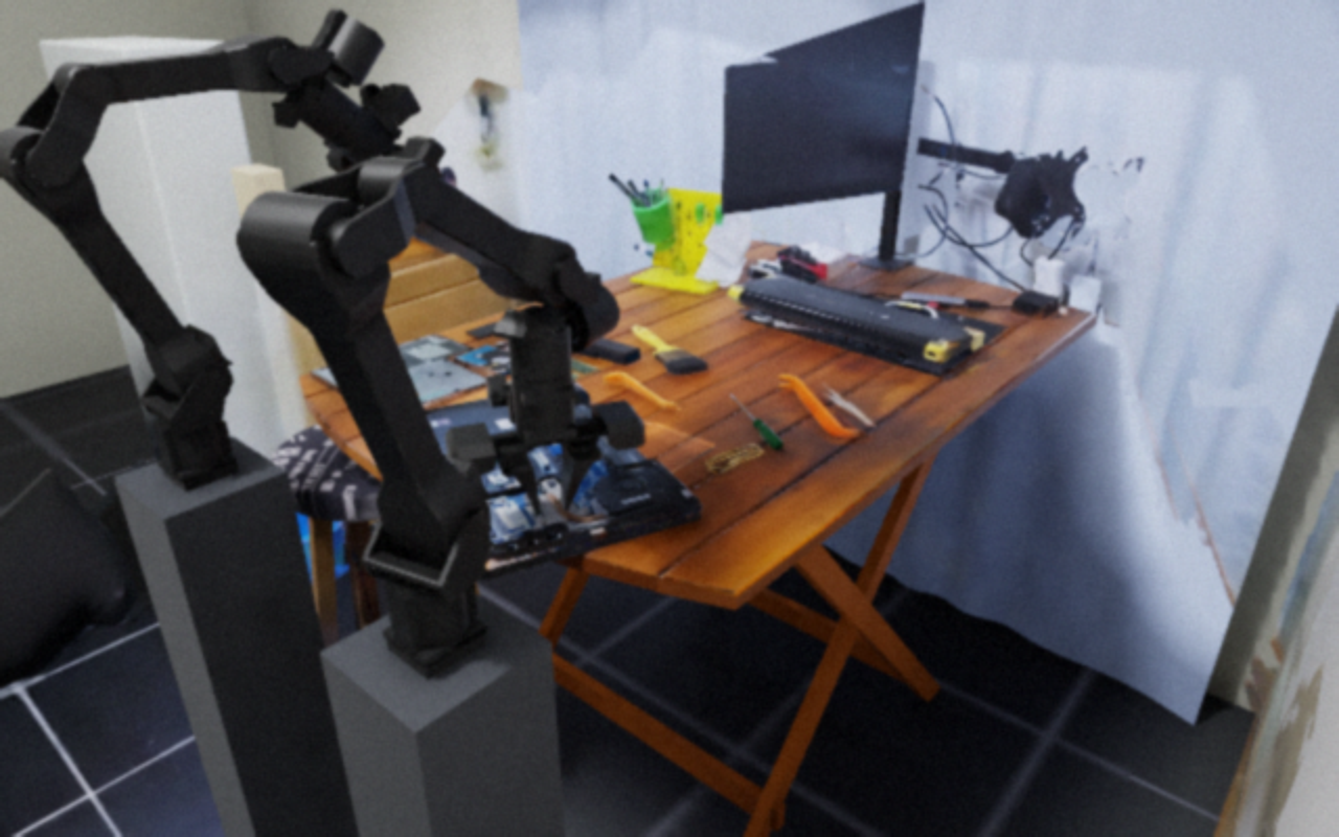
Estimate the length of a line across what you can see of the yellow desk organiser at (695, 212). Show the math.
Physical size ≈ 18.8 cm
Edge pixels: (672, 288), (690, 190)
Apparent size = √((690 − 672)² + (288 − 190)²) = 100 px
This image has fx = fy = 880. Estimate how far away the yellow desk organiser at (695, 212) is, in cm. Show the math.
Distance = focal length × physical size / apparent size = 880 × 18.8 / 100 = 165.4 cm
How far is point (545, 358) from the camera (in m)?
0.793
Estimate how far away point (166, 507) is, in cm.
97.0
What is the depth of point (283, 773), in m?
1.166
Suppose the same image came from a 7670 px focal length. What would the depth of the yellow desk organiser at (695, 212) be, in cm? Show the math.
Distance = focal length × physical size / apparent size = 7670 × 18.8 / 100 = 1442.0 cm
